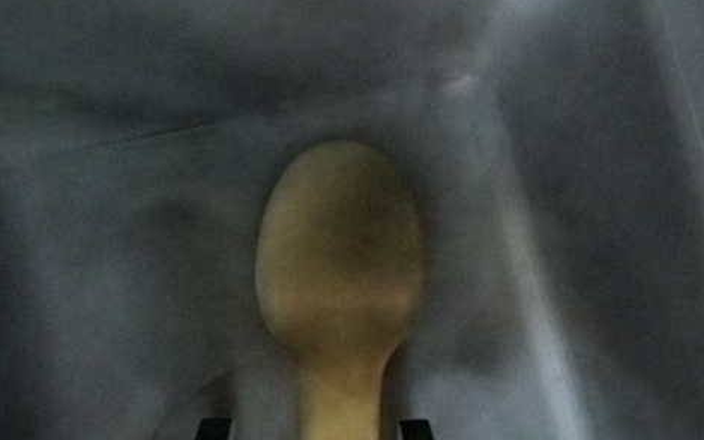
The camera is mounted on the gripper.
[request] depth of the wooden utensil at x=347, y=197
[reply] 0.198 meters
[request] Give me the depth of the surface at x=270, y=221.
[reply] 0.195 meters
[request] what depth is the surface at x=373, y=293 at
[reply] 0.190 meters
